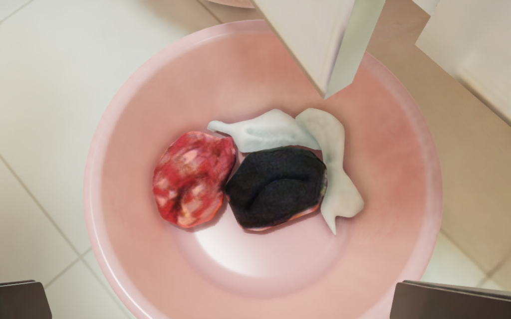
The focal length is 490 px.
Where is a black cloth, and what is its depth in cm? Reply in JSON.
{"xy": [271, 200], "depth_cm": 48.7}
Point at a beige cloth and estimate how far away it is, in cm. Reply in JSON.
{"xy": [346, 194], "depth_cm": 49.8}
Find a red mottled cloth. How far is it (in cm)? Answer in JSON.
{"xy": [182, 201], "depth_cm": 48.7}
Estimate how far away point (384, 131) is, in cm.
47.3
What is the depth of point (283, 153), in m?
0.512
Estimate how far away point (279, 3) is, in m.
0.218
